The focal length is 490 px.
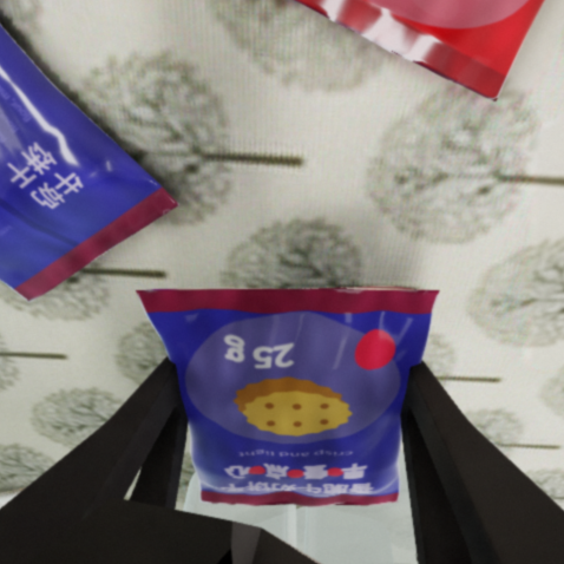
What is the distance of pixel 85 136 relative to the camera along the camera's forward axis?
0.135m

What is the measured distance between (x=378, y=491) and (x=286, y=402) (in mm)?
58

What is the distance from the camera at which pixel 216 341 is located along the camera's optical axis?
122 millimetres

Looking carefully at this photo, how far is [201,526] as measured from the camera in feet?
0.054

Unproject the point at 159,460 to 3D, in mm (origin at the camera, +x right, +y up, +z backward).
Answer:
(-30, -45, -124)

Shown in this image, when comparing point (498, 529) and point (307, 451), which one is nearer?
point (498, 529)

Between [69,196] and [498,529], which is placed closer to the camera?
[498,529]

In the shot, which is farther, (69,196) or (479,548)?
(69,196)

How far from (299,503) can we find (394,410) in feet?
0.206

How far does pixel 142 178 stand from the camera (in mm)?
144

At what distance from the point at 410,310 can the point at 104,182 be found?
9.1 centimetres

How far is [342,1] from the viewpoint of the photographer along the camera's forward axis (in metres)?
0.113

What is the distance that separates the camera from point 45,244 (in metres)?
0.157

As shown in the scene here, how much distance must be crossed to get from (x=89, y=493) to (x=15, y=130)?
94mm

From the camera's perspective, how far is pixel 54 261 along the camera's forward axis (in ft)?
0.538

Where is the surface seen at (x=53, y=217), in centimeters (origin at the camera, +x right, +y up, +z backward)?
(-6.6, 1.8, -14.8)

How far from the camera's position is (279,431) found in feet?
0.434
